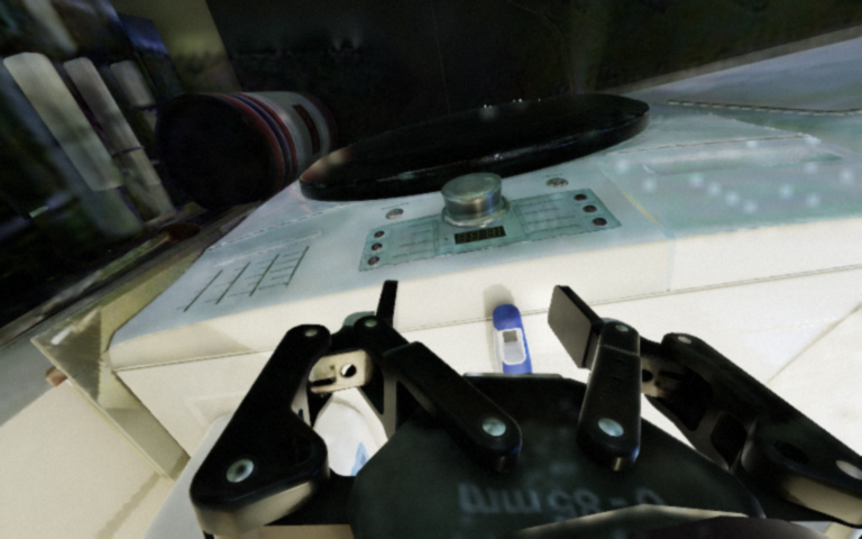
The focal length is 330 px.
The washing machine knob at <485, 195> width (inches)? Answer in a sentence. My estimate is 1.9 inches.
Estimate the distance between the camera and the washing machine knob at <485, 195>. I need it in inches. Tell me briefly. Maybe 10.4 inches.
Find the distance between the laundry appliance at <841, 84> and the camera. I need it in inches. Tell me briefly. Close to 21.2 inches.
